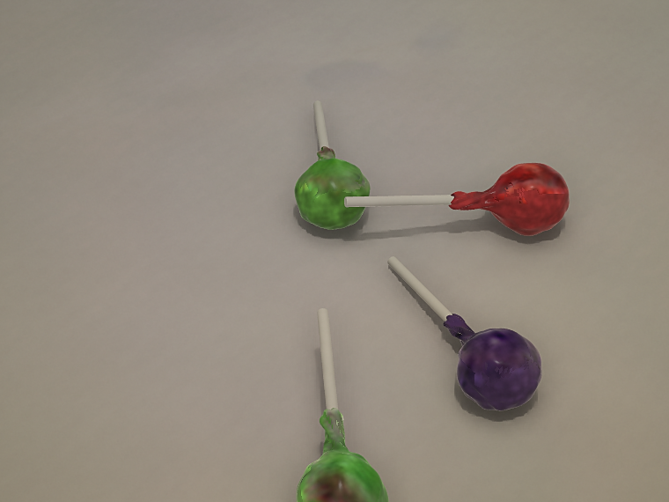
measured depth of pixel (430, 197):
514mm.
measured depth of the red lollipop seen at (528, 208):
515mm.
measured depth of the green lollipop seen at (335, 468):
410mm.
